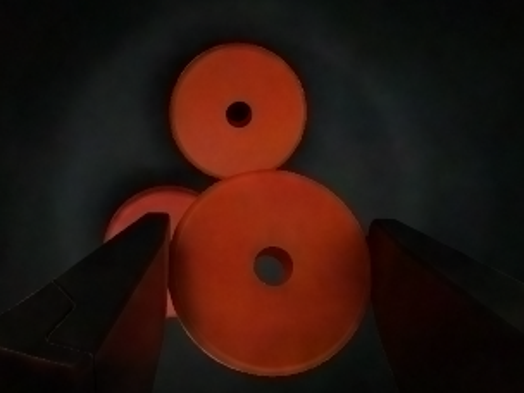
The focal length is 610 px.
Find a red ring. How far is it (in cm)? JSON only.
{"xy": [200, 290], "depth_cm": 10.6}
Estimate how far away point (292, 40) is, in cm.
17.0
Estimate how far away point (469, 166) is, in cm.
17.0
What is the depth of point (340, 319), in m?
0.105
